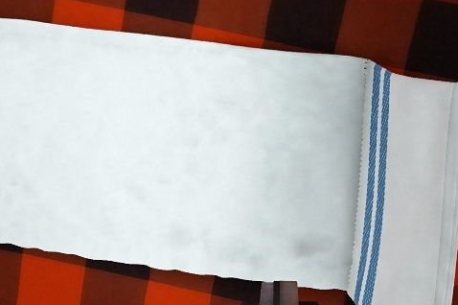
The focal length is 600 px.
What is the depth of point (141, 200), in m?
0.357
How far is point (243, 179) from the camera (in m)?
0.349
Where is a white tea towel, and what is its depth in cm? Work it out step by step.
Position in the image: (77, 143)
Edges: (205, 274), (230, 45)
Size in the image = √((230 - 205)² + (274 - 45)²) = 230 px
Actual size ≈ 13.8 cm
Depth = focal length · actual size / size in the image = 600 · 13.8 / 230 = 36.0 cm
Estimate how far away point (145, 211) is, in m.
0.357
